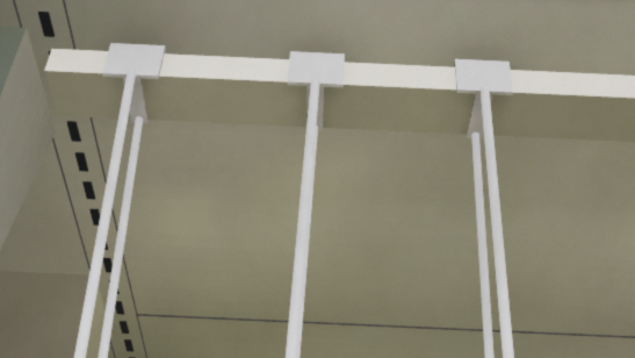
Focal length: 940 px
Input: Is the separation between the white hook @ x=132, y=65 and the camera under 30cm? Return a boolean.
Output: false
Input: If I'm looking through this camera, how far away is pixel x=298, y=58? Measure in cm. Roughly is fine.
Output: 44
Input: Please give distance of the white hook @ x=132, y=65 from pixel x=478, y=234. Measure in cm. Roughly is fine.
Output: 18
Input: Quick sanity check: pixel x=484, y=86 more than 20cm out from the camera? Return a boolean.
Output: true
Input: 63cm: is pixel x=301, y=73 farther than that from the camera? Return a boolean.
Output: false
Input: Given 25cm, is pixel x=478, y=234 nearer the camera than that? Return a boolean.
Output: false
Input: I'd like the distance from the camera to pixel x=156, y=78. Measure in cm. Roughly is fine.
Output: 44
